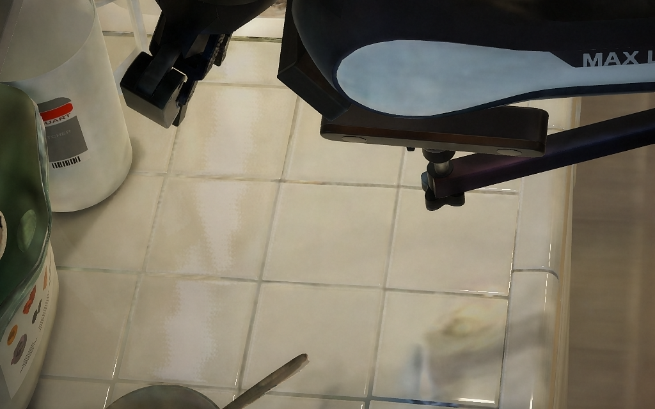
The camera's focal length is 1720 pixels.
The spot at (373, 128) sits 1.29 meters from the camera.
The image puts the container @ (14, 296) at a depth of 1.35 meters.
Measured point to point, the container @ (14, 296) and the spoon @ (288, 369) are 0.23 meters apart.
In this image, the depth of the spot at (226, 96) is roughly 1.68 meters.
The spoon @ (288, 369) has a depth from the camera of 1.39 meters.
